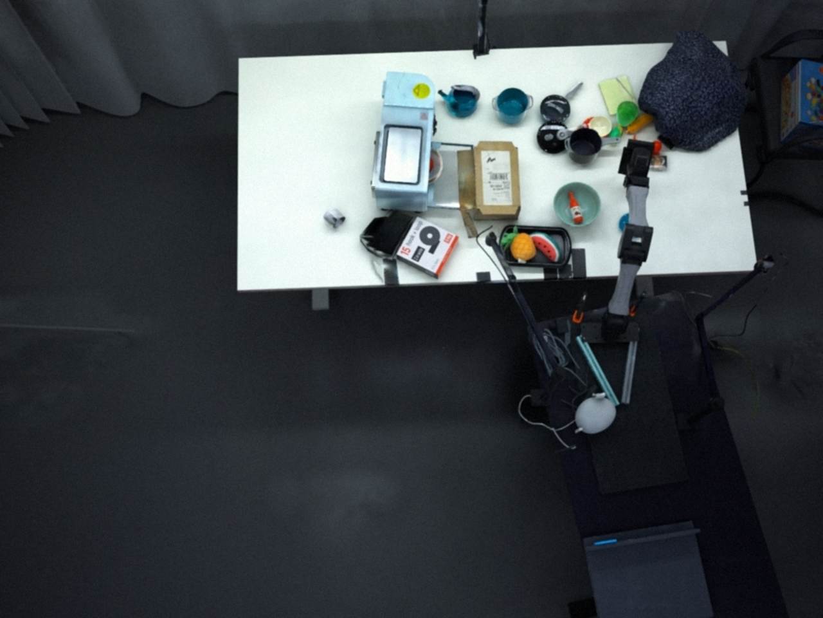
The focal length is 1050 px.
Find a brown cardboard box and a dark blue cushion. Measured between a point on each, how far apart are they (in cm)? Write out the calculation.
Brown cardboard box: pixel (494, 192), depth ≈ 366.5 cm
Dark blue cushion: pixel (716, 102), depth ≈ 376.5 cm
Difference in the image plane ≈ 87.2 cm
Depth difference = 376.5 - 366.5 = 10.0 cm
Straight-line distance = √(difference in the image plane² + depth difference²) = √(87.2² + 10.0²) = 87.8 cm
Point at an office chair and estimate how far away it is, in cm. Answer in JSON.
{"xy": [768, 90], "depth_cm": 425.2}
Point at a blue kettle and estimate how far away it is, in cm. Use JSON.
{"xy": [463, 100], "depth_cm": 389.1}
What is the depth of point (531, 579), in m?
4.163
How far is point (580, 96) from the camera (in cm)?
389.8
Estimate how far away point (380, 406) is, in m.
4.356
